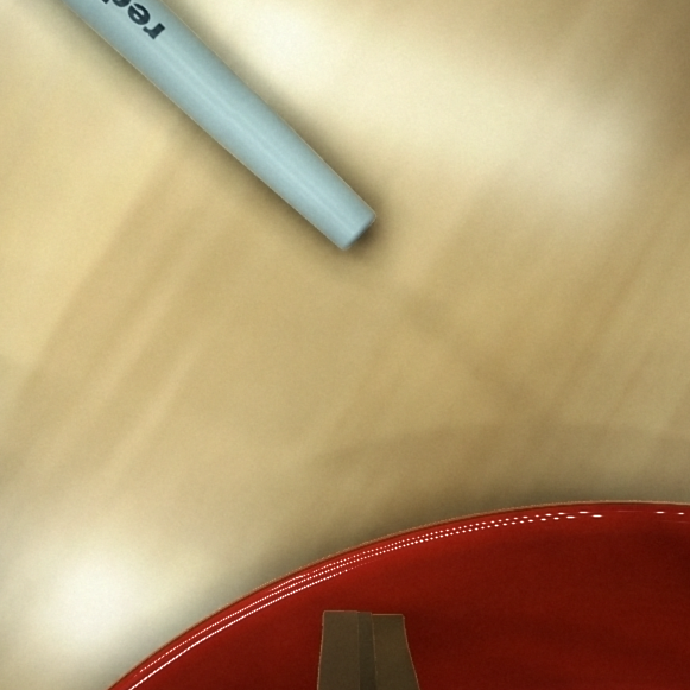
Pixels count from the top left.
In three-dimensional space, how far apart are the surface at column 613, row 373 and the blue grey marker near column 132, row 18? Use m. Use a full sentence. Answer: The surface at column 613, row 373 and the blue grey marker near column 132, row 18 sit about 0.106 m from each other.
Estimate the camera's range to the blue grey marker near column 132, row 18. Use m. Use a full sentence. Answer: From where the picture was taken, the blue grey marker near column 132, row 18 is about 0.180 m away.
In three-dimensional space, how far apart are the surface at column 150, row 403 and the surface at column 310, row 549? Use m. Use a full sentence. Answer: The vector from the surface at column 150, row 403 to the surface at column 310, row 549 has a length of 0.040 m.
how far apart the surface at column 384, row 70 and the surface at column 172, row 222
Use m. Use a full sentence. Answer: In the real scene, the surface at column 384, row 70 and the surface at column 172, row 222 are separated by 0.047 m, point to point.
